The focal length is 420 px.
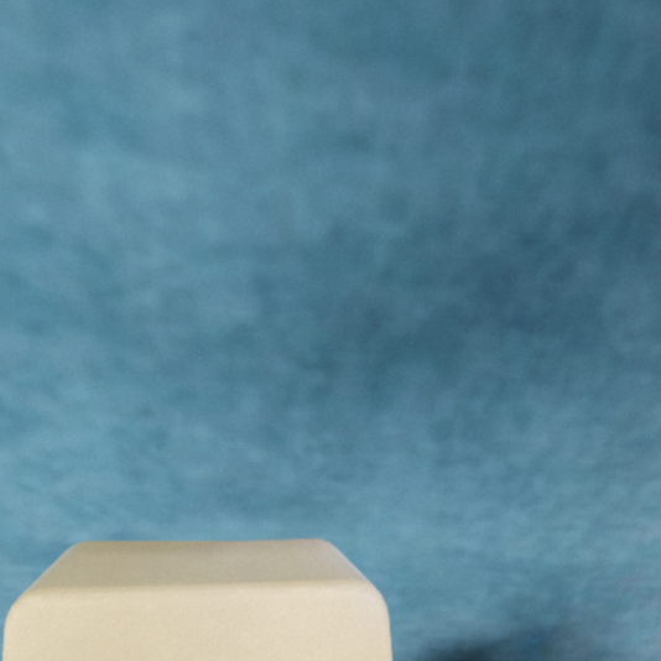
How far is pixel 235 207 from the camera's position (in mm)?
140

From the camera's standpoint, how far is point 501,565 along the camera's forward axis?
228 mm

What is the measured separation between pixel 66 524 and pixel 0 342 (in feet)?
0.310

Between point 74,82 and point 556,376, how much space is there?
0.659ft

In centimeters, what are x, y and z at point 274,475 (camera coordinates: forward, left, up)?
(18.3, 2.9, -6.5)

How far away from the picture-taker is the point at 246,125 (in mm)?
133

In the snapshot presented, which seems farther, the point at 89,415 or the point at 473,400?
the point at 473,400

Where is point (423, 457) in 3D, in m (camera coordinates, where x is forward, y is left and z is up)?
(0.194, -0.033, -0.055)

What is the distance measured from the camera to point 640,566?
0.798 feet

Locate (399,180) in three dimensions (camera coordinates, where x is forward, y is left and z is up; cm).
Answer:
(15.0, -1.7, 4.8)

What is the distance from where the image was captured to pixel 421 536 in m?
0.212

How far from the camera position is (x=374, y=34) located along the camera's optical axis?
134mm

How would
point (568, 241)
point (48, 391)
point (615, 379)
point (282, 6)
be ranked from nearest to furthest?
1. point (282, 6)
2. point (48, 391)
3. point (568, 241)
4. point (615, 379)

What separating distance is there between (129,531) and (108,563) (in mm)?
127

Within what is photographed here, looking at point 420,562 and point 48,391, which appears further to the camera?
point 420,562

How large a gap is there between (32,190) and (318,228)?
0.098 m

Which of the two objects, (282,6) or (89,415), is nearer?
(282,6)

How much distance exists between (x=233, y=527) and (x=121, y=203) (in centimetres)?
15.0

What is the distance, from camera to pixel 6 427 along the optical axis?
14.7cm

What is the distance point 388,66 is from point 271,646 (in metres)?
0.151

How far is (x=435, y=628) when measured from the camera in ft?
0.781

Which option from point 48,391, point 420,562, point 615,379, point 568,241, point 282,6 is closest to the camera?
point 282,6

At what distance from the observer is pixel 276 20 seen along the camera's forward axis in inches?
4.95
